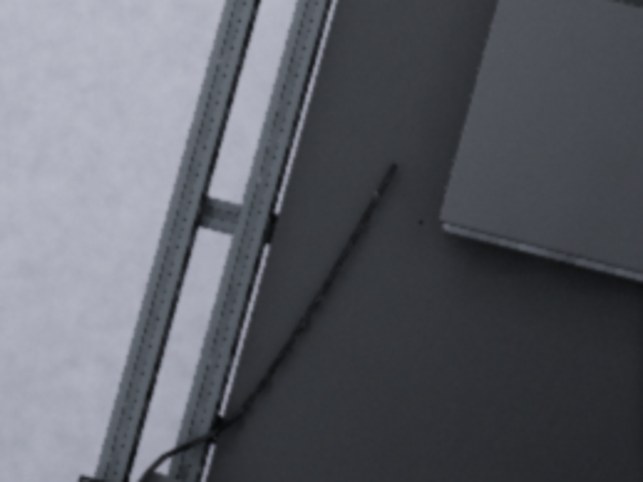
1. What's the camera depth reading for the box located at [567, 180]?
4.49 m
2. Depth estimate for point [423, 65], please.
4.60 m
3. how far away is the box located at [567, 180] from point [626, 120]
0.08 m
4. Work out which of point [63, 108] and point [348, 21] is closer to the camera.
Point [348, 21]
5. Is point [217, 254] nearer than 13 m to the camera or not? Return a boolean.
True
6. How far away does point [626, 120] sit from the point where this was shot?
4.49 m
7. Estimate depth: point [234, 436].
4.57 m
